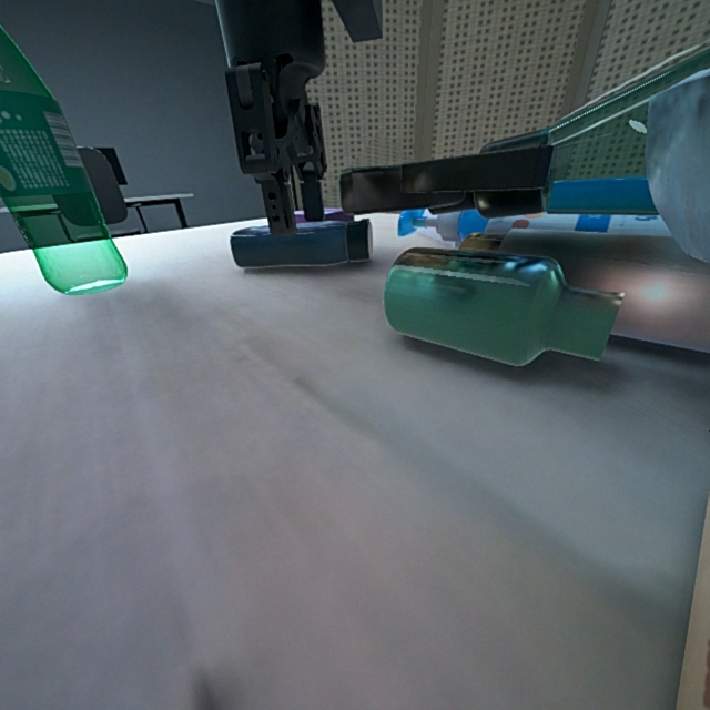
Input: Which lies at a shorter distance from the camera: the green soda bottle located at 74,263 or the point at 296,392?
A: the point at 296,392
B: the green soda bottle located at 74,263
Output: A
Input: What's the distance from my viewpoint to the dark grey bottle located at 310,249?
A: 276mm
B: 136mm
C: 194mm
Output: A
Input: Can you tell how far the point at 383,463 is from the camera?
A: 216mm
B: 90mm
C: 139mm
Output: B
